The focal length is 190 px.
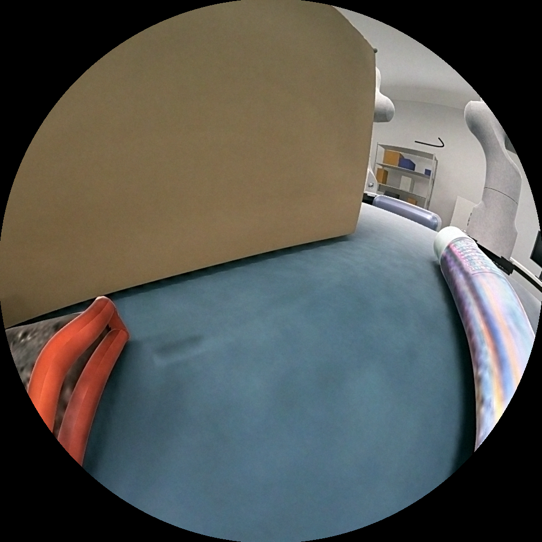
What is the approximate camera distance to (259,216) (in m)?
0.074

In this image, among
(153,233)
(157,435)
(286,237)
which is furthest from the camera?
(286,237)

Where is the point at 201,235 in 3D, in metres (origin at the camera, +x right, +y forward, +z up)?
(-0.025, 0.063, 0.012)

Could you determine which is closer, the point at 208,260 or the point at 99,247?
the point at 99,247

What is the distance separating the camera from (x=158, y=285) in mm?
63

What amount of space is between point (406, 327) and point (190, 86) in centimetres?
10.6

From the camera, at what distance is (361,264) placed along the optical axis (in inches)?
3.70

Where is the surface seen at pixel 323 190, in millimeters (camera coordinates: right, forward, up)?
(27, 88, 41)

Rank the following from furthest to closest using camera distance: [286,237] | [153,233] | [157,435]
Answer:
[286,237]
[153,233]
[157,435]

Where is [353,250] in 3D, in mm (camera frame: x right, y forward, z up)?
(52, 111, 13)

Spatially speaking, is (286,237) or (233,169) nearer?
(233,169)

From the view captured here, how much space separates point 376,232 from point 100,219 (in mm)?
196

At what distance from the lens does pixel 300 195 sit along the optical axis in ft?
0.267

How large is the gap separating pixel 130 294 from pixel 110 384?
1.45 inches

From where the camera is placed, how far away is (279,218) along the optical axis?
0.081 meters

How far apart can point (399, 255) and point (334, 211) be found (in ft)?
0.205

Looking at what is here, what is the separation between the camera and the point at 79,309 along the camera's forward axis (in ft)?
0.142

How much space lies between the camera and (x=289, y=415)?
0.030 meters

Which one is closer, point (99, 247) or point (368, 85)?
point (99, 247)

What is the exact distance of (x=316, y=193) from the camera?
0.087 meters

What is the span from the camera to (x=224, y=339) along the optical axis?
4.7cm

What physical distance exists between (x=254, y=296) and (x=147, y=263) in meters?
0.039

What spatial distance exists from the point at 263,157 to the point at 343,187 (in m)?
0.058
